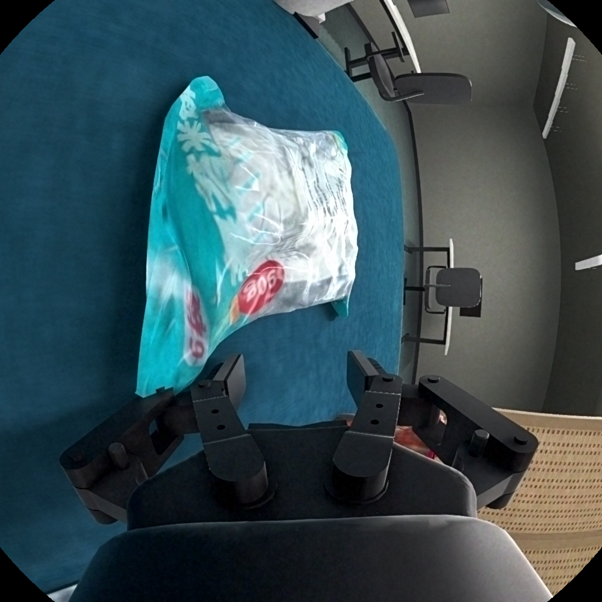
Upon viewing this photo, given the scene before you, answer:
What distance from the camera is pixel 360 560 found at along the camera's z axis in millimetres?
14

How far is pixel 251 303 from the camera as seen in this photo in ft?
0.415

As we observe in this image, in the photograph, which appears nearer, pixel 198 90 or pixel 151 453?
pixel 151 453

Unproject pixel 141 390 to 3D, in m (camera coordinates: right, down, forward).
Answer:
(-0.060, 0.034, 0.085)

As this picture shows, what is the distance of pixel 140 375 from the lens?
8.5 centimetres

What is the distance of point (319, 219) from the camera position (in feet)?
0.485

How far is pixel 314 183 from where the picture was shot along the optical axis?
15.5cm

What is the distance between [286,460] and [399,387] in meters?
0.055

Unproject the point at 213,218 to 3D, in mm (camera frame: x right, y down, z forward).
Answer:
(-37, -35, 105)

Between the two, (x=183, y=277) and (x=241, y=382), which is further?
(x=241, y=382)

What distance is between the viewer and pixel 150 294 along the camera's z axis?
91 mm

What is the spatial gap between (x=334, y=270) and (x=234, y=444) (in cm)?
14.8

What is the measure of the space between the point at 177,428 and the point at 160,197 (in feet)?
0.311

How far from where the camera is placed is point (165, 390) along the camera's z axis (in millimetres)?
94

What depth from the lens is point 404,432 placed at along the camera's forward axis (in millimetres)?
224

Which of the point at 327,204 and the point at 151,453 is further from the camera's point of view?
the point at 327,204

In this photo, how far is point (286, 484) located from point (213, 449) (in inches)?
0.73

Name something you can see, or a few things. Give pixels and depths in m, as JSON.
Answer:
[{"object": "snack bag", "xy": [228, 241], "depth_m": 0.109}]
